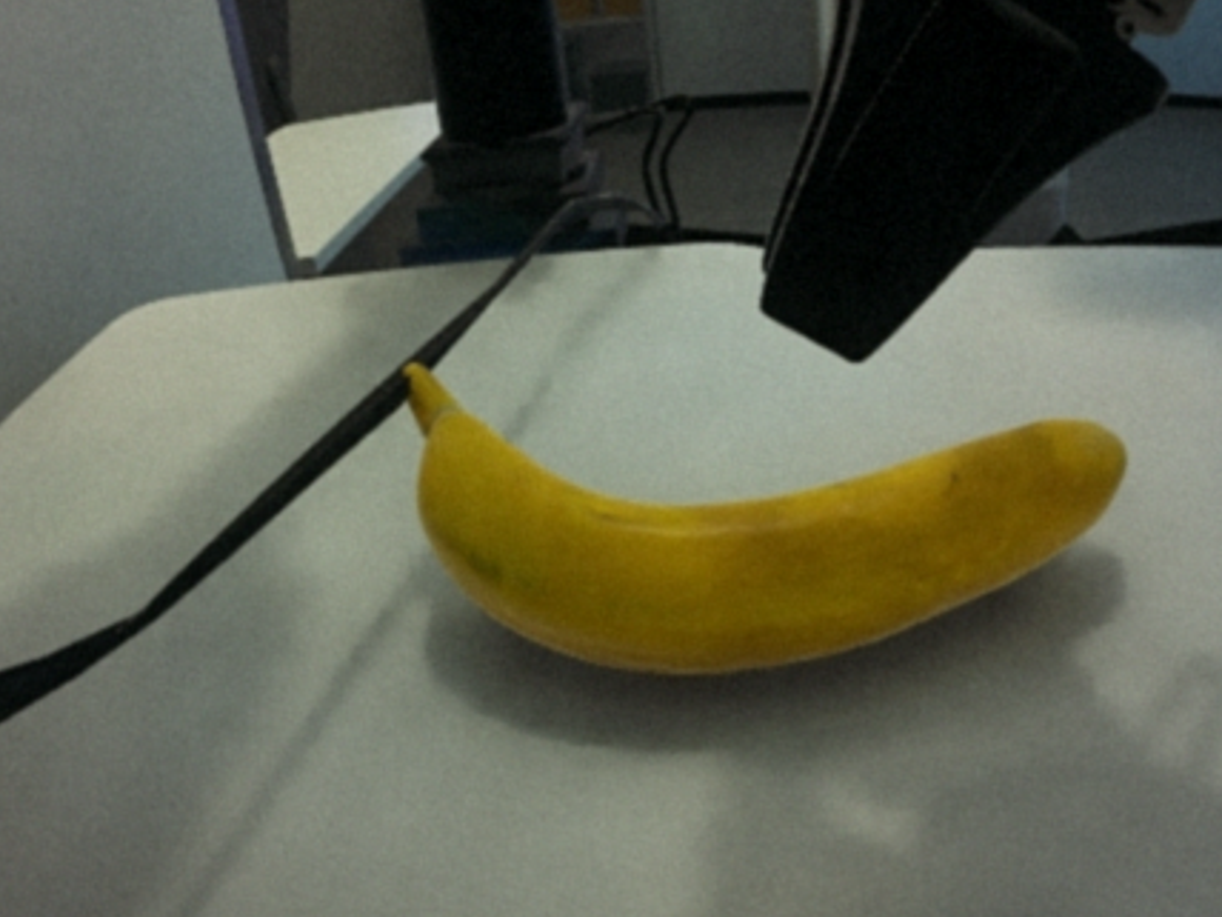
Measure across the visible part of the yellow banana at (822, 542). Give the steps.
Real size ≈ 15.0 cm
Opposite edges: (417, 508), (1044, 561)
Size in the image = √((1044 - 417)² + (561 - 508)²) = 629 px
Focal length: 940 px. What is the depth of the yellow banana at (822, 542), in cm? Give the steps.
Depth = focal length × real size / size in the image = 940 × 15.0 / 629 = 22.4 cm
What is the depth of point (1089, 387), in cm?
31.3
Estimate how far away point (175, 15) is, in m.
0.614
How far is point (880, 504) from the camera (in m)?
0.203
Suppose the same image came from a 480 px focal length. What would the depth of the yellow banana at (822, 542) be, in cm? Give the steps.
Depth = focal length × real size / size in the image = 480 × 15.0 / 629 = 11.4 cm
